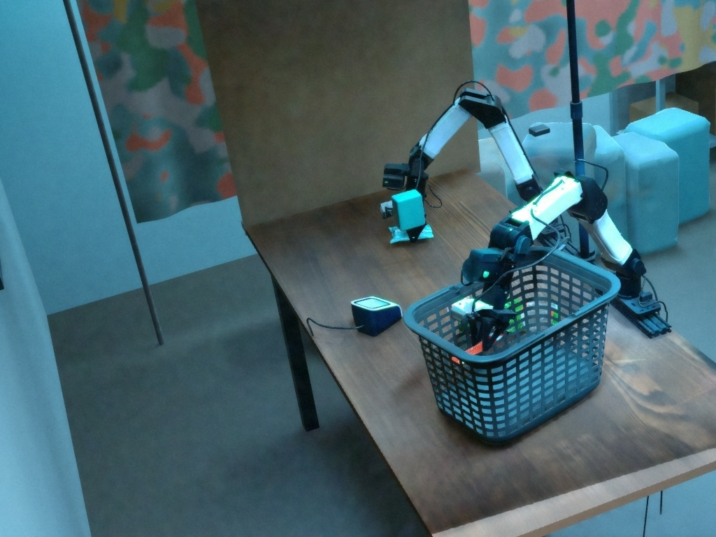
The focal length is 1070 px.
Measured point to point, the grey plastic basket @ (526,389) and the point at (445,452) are 0.26 m apart.
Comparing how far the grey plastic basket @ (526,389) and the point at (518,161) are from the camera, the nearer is the grey plastic basket @ (526,389).
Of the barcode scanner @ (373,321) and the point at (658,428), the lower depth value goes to the point at (658,428).
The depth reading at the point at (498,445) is 2.35 m.
